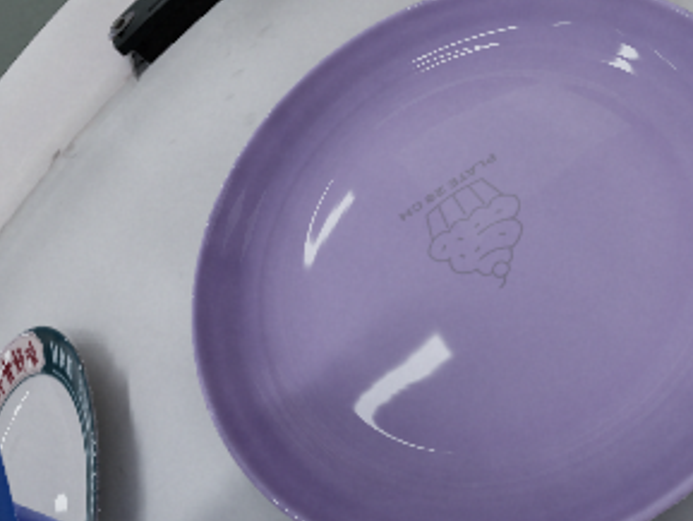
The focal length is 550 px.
The image puts the spot at pixel <564, 366> at a depth of 13.6cm.
The estimated depth of the spot at pixel <499, 291> from the camera is 15.5cm.
For the spot at pixel <360, 294> versus the purple plate seen at <497, 322>, the deeper object is the spot at pixel <360, 294>.
